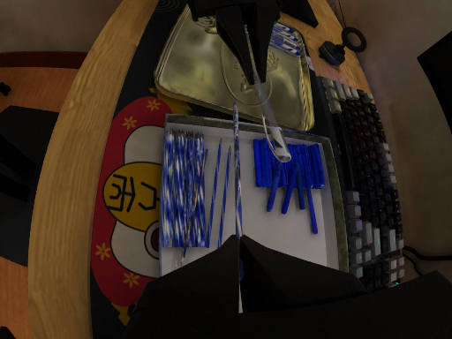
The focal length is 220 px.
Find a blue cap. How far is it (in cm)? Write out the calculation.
Location: (265, 184)
Endpoints: (259, 139), (264, 188)
Size in pixels = sqrt((264 - 259)^2 + (188 - 139)^2) = 49 px
Physical size ≈ 5.7 cm
Distance from the camera = focal length * physical size / size in pixels = 220 * 5.7 / 49 = 25.6 cm
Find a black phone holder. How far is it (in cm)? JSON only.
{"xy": [325, 52], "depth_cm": 37.4}
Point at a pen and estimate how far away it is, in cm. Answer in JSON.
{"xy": [277, 132], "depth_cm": 16.8}
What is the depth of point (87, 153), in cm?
19.2
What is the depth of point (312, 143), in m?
0.270
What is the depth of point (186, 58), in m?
0.262
